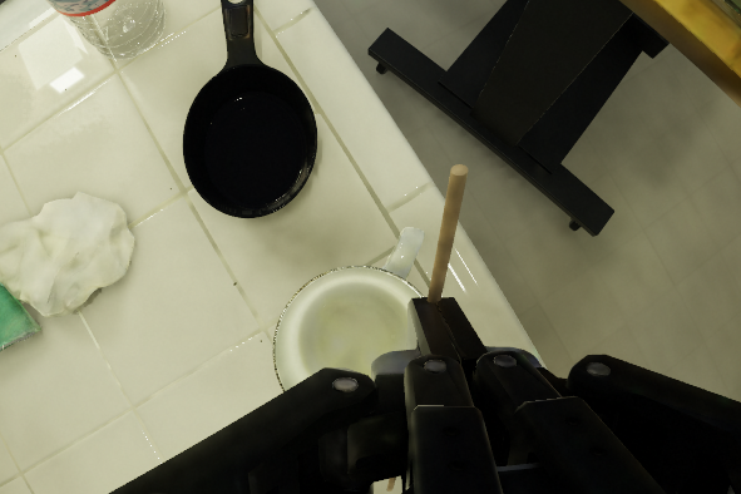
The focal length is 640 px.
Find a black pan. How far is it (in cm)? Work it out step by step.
Position in the image: (242, 153)
Edges: (203, 85), (314, 114)
Size in the image = √((314 - 203)² + (114 - 85)²) = 115 px
Physical size ≈ 7.6 cm
Depth = focal length · physical size / size in the image = 640 · 7.6 / 115 = 42.3 cm
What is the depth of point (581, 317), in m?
1.319
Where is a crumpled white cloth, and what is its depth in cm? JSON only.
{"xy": [47, 253], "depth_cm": 43.4}
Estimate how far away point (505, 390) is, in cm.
11.2
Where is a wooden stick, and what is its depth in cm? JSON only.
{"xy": [449, 213], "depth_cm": 13.8}
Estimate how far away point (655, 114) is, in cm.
135.4
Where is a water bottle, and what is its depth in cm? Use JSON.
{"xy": [124, 19], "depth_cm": 39.5}
